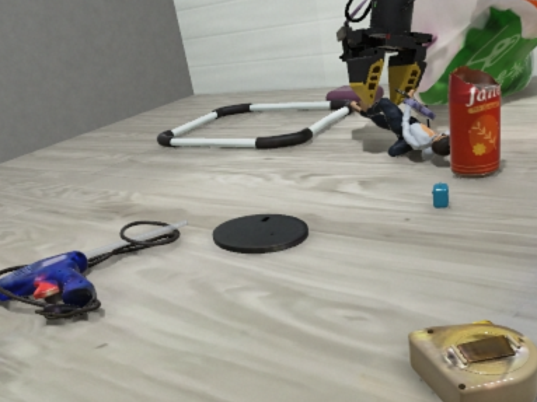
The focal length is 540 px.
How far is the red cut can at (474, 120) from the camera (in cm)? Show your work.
True span ~ 13.2 cm
Edge pixels: (474, 70), (474, 179)
Span in pixels = 179 - 70 = 109 px
Distance from the camera = focal length * true span / span in pixels = 540 * 13.2 / 109 = 65.4 cm
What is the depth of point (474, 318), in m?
0.41
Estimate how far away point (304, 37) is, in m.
1.38
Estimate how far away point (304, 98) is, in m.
1.32
